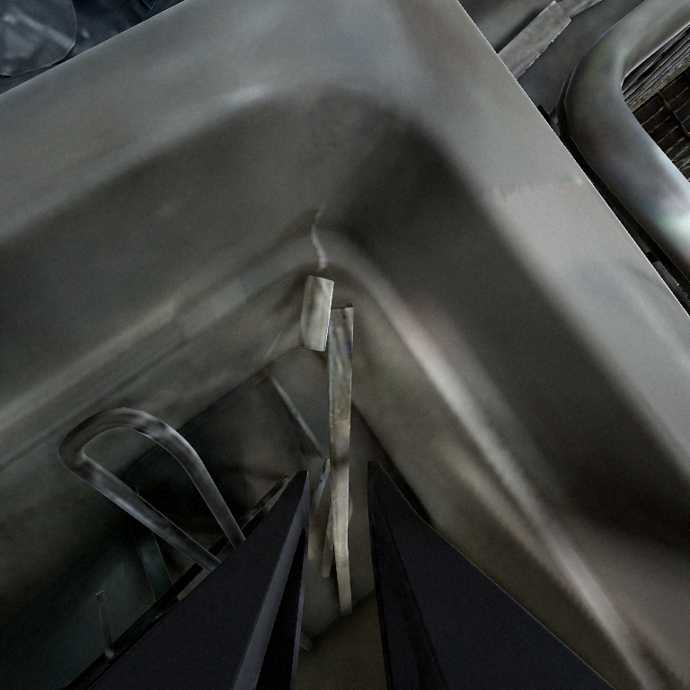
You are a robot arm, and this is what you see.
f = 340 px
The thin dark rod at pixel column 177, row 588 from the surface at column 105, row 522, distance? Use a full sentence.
Taking depth into account, the thin dark rod at pixel column 177, row 588 and the surface at column 105, row 522 are 6.3cm apart.

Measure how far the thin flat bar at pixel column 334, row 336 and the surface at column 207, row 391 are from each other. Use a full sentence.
The straight-line distance between the thin flat bar at pixel column 334, row 336 and the surface at column 207, row 391 is 7.1cm.

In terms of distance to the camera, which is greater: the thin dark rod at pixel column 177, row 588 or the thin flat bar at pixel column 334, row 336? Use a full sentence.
Of the thin dark rod at pixel column 177, row 588 and the thin flat bar at pixel column 334, row 336, the more distant from the viewpoint is the thin dark rod.

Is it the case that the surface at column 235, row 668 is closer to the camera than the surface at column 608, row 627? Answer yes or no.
Yes

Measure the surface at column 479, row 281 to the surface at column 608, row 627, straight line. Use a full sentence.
Measured in 3D, the distance from the surface at column 479, row 281 to the surface at column 608, row 627 is 8.4cm.

